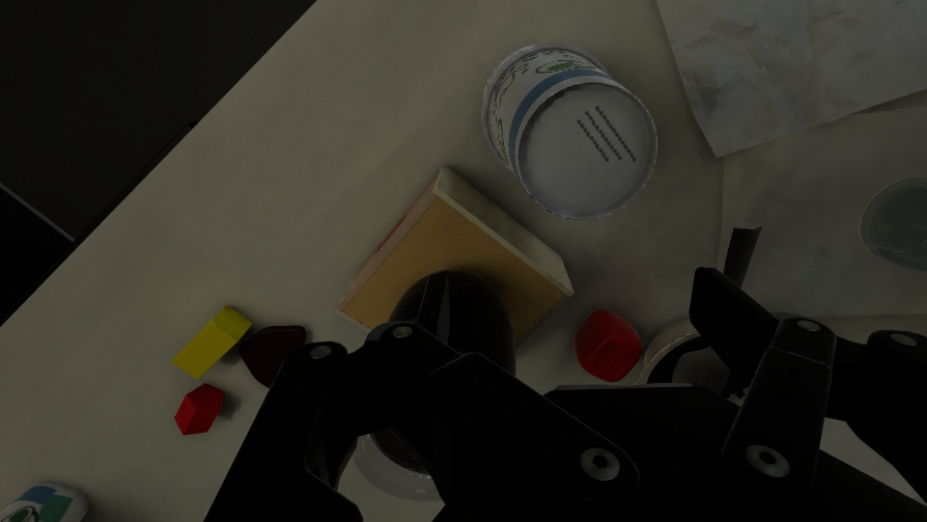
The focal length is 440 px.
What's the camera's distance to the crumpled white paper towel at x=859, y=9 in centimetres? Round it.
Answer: 32 centimetres
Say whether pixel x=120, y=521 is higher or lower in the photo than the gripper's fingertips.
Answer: lower
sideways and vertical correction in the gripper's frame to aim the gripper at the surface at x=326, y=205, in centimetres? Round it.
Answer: 16 centimetres to the left, then 3 centimetres down
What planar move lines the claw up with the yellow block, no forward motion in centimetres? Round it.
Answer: 28 centimetres to the left, then 16 centimetres down
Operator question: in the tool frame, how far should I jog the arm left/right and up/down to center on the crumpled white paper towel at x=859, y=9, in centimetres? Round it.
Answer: 24 centimetres to the right, then 12 centimetres up
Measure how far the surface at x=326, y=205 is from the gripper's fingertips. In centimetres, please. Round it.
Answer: 26 centimetres
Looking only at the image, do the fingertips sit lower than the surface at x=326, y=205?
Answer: yes
